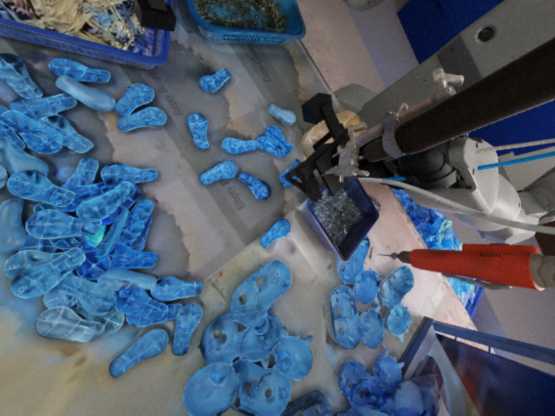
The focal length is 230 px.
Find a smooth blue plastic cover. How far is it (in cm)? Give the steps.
Location: (8, 229)
Edge pixels: (8, 200), (8, 254)
Size in the image = 254 - 200 = 54 px
True size ≈ 7.0 cm
Distance from the camera = focal length × true size / size in the image = 230 × 7.0 / 54 = 29.8 cm
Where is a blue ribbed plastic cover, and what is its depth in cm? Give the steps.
Location: (35, 139)
Edge pixels: (24, 142), (35, 121)
Size in the image = √((35 - 24)² + (142 - 121)²) = 24 px
True size ≈ 3.4 cm
Distance from the camera = focal length × true size / size in the image = 230 × 3.4 / 24 = 32.6 cm
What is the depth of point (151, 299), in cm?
34.6
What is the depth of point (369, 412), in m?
0.395
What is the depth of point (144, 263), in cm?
35.9
